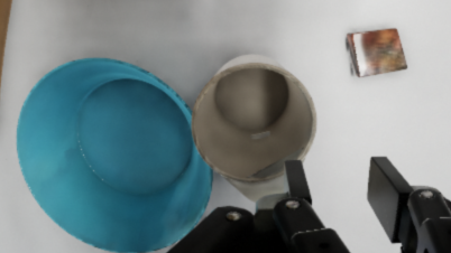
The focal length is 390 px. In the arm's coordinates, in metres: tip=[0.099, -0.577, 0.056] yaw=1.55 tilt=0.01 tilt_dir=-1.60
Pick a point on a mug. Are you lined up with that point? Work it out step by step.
Mug: pixel (275, 108)
Where the gripper would land: (307, 114)
Gap right in the image ≈ -0.019 m
Gap up in the image ≈ -0.018 m
Image right, in the arm's axes = (cos(yaw), sin(yaw)) = (cos(1.55), sin(1.55)) = (0.021, 1.000)
Image up, in the arm's axes = (-sin(yaw), cos(yaw)) = (-1.000, 0.021)
Move = gap right · image right + gap up · image up = -0.019 · (0.021, 1.000) + (-0.018) · (-1.000, 0.021) = (0.018, -0.019) m
Target = tip + move = (0.099, -0.577) + (0.018, -0.019) = (0.117, -0.596) m
Distance to move = √(0.018² + (-0.019)²) = 0.026 m
Lined up (within 0.02 m)? 0.026 ≥ 0.02, so no
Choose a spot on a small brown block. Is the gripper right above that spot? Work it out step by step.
Small brown block: pixel (386, 53)
Where the gripper would land: (307, 114)
Gap right in the image ≈ 0.079 m
Gap up in the image ≈ 0.033 m
Image right, in the arm's axes = (cos(yaw), sin(yaw)) = (cos(1.55), sin(1.55)) = (0.021, 1.000)
Image up, in the arm's axes = (-sin(yaw), cos(yaw)) = (-1.000, 0.021)
Move = gap right · image right + gap up · image up = 0.079 · (0.021, 1.000) + 0.033 · (-1.000, 0.021) = (-0.031, 0.080) m
Target = tip + move = (0.099, -0.577) + (-0.031, 0.080) = (0.068, -0.497) m
Distance to move = √((-0.031)² + 0.080²) = 0.086 m
Lined up (within 0.02 m)? 0.086 ≥ 0.02, so no
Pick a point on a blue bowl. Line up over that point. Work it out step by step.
Blue bowl: pixel (107, 161)
Where the gripper would land: (307, 114)
Gap right in the image ≈ -0.186 m
Gap up in the image ≈ -0.071 m
Image right, in the arm's axes = (cos(yaw), sin(yaw)) = (cos(1.55), sin(1.55)) = (0.021, 1.000)
Image up, in the arm's axes = (-sin(yaw), cos(yaw)) = (-1.000, 0.021)
Move = gap right · image right + gap up · image up = -0.186 · (0.021, 1.000) + (-0.071) · (-1.000, 0.021) = (0.067, -0.187) m
Target = tip + move = (0.099, -0.577) + (0.067, -0.187) = (0.166, -0.764) m
Distance to move = √(0.067² + (-0.187)²) = 0.199 m
Already lined up (within 0.02 m)? 0.199 ≥ 0.02, so no
